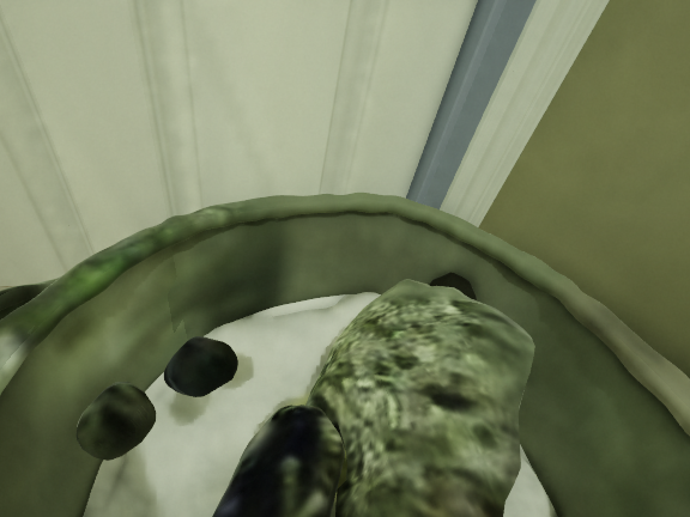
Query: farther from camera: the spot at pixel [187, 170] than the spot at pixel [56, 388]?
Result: Yes
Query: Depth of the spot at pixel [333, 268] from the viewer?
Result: I'd say 16.7 inches.
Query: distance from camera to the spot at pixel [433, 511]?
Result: About 6.1 inches.
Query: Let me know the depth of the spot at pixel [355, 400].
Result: It's about 8.9 inches away.
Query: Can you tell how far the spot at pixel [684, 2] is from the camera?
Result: It's roughly 10.3 inches from the lens.
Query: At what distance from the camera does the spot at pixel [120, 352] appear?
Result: That's 9.8 inches.
